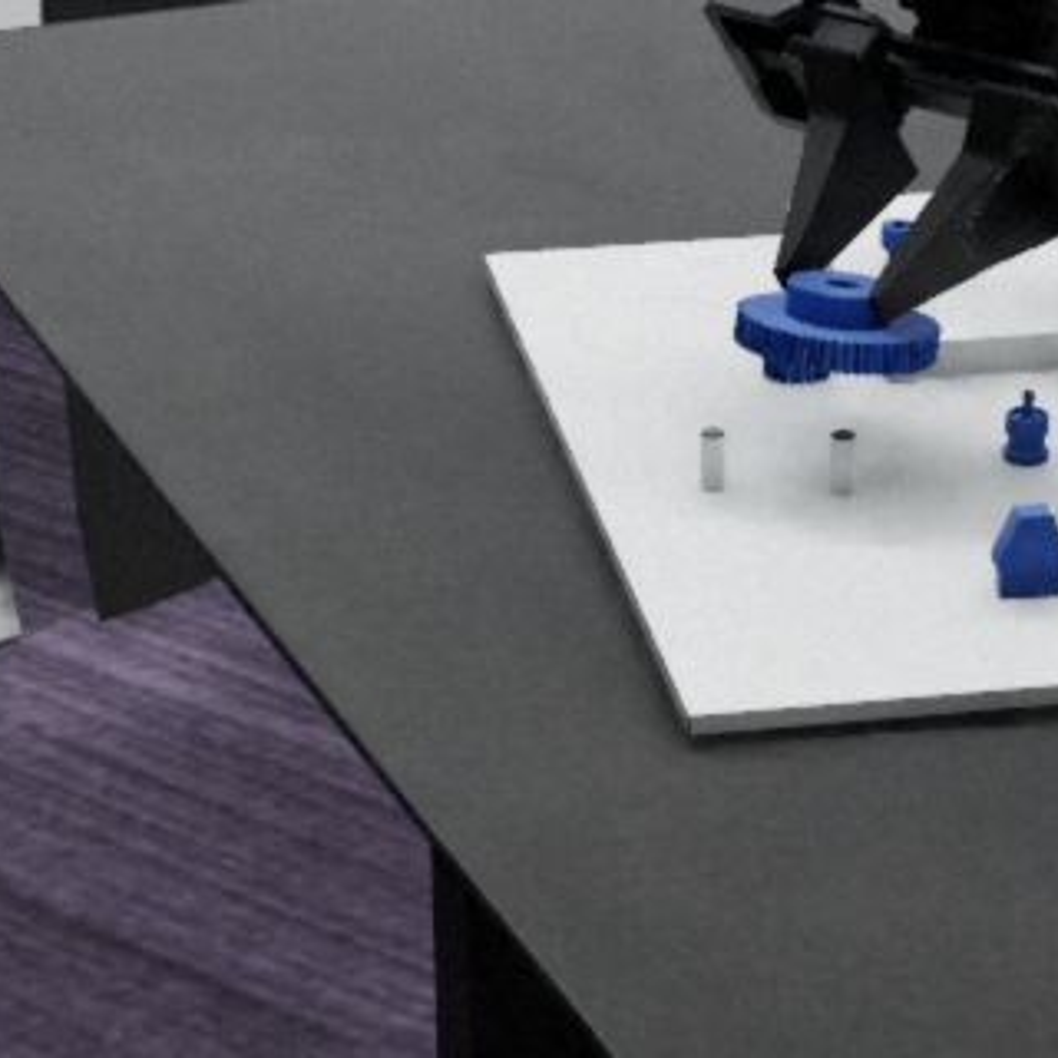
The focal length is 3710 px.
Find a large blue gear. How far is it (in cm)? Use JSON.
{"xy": [828, 312], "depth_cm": 111.9}
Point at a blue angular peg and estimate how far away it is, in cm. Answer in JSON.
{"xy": [1026, 557], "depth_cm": 106.2}
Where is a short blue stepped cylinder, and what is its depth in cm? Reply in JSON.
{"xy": [1023, 424], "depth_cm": 115.5}
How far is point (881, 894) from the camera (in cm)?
92.9
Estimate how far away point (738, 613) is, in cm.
106.3
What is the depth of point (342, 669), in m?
1.053
